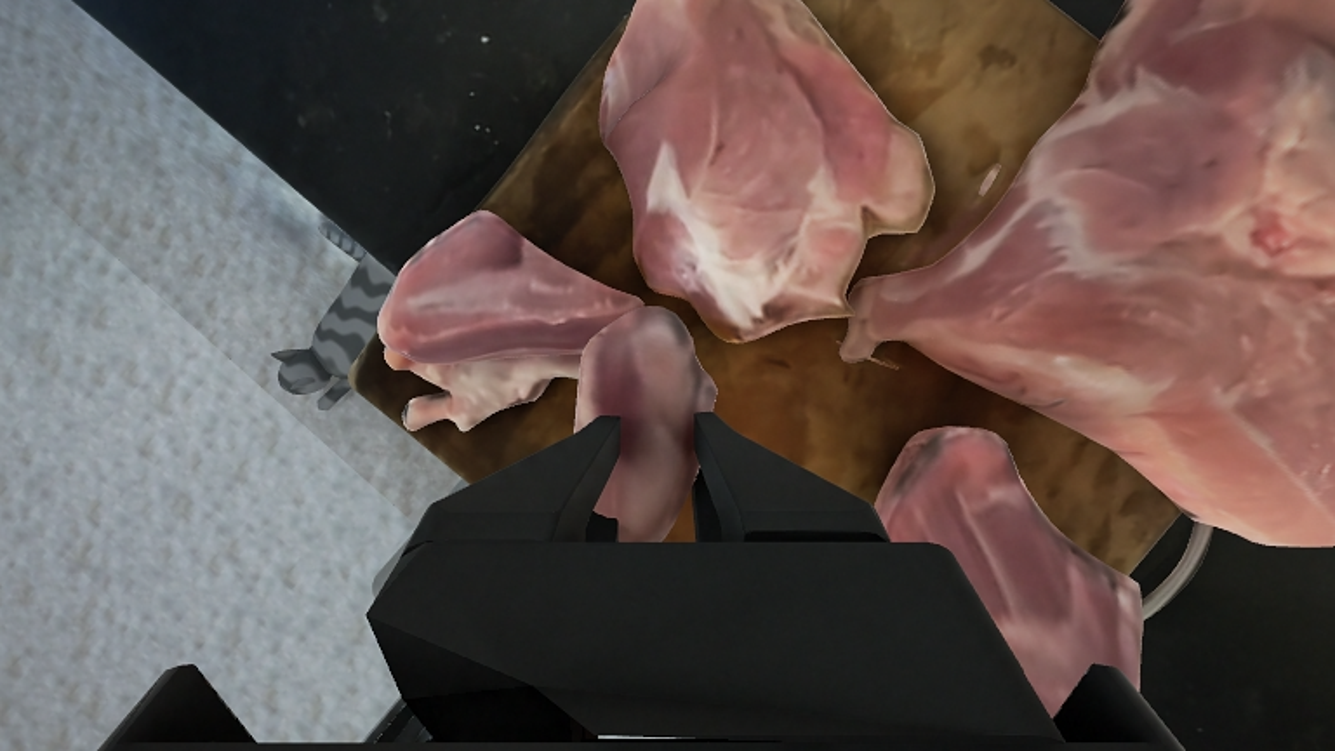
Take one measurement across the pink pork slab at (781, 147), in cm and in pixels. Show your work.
True size ≈ 10.1 cm
Opposite edges: (627, 190), (893, 117)
Size in the image = √((893 - 627)² + (190 - 117)²) = 276 px
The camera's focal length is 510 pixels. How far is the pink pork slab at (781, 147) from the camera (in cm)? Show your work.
Distance = focal length · true size / size in the image = 510 · 10.1 / 276 = 18.7 cm
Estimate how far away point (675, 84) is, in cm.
17.0
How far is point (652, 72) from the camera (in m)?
0.173
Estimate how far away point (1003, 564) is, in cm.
15.5
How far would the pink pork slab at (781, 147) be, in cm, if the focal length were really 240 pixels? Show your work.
Distance = focal length · true size / size in the image = 240 · 10.1 / 276 = 8.8 cm
